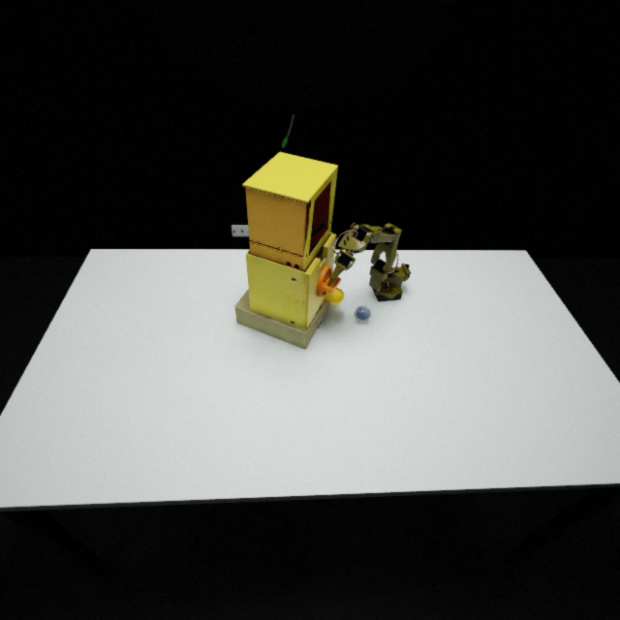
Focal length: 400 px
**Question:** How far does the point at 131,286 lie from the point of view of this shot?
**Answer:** 1330 millimetres

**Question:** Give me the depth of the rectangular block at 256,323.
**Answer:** 1190 millimetres

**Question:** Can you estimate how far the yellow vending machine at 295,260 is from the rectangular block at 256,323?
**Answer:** 288 millimetres

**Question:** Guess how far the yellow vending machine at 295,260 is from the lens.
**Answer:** 987 millimetres

